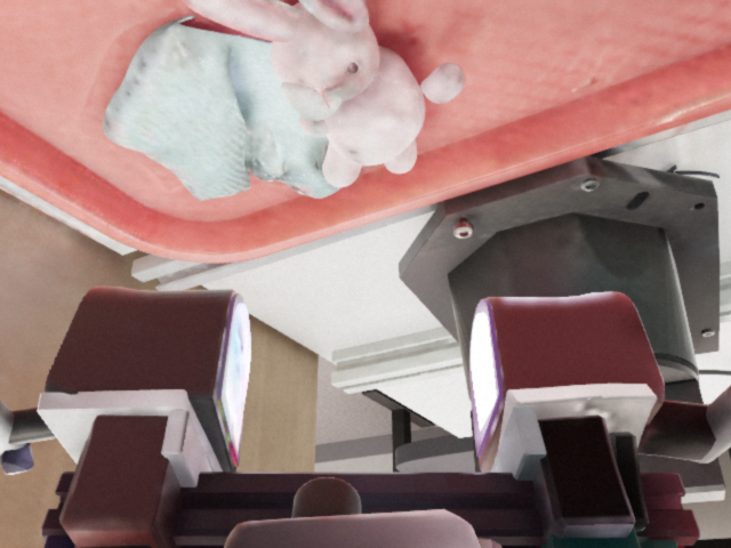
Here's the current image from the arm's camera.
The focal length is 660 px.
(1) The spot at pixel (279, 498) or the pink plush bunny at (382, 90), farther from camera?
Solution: pink plush bunny at (382, 90)
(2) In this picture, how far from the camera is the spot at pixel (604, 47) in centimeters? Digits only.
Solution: 23.9
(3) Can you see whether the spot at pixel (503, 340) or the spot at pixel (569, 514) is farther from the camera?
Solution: spot at pixel (503, 340)
